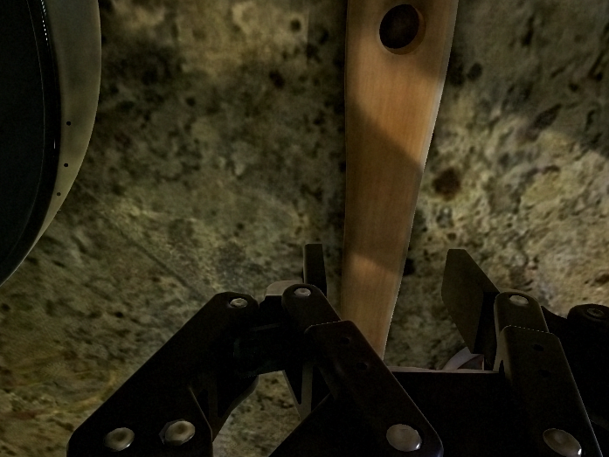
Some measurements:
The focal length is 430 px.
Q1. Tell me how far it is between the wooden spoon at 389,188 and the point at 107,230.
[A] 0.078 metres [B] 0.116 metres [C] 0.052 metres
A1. B

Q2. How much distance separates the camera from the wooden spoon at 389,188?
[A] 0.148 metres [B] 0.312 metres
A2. A

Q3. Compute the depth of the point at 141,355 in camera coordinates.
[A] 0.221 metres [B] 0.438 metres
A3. A

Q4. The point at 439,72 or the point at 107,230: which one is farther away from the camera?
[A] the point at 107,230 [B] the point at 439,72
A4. A

